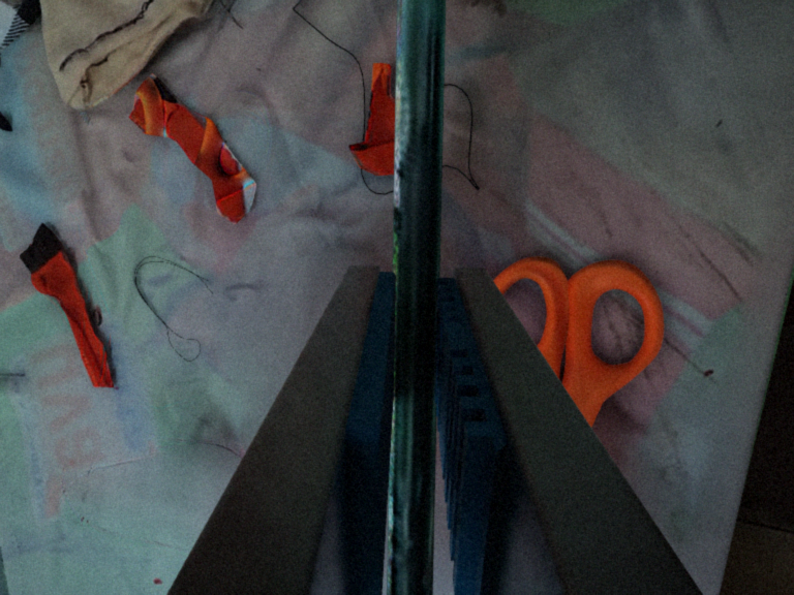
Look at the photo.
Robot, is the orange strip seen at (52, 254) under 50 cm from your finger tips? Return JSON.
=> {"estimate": true}
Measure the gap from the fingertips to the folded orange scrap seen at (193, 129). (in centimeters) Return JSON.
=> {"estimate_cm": 17.4}
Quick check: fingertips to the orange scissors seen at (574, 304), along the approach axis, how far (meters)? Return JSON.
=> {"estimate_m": 0.075}
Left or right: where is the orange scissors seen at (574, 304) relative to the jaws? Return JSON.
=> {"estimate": "right"}
